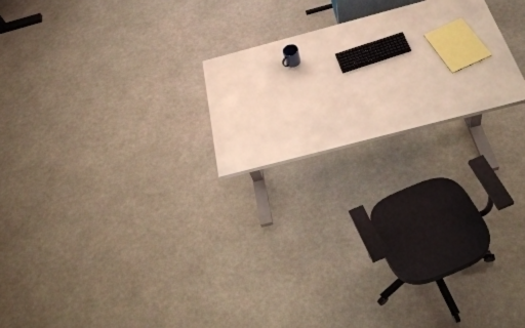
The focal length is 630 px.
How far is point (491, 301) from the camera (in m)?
3.141
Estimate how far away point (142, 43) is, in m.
4.595
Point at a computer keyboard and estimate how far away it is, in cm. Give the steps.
Pixel: (377, 47)
Edges: (338, 63), (406, 41)
Span in pixels = sqrt((406 - 338)^2 + (63 - 41)^2) = 71 px
True span: about 35.7 cm
Depth = focal length * true span / span in pixels = 630 * 35.7 / 71 = 316.8 cm
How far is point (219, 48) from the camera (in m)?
4.404
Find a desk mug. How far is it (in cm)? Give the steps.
Pixel: (290, 58)
Edges: (291, 44), (291, 67)
Span in pixels = 67 - 44 = 23 px
True span: about 11.7 cm
Depth = focal length * true span / span in pixels = 630 * 11.7 / 23 = 320.5 cm
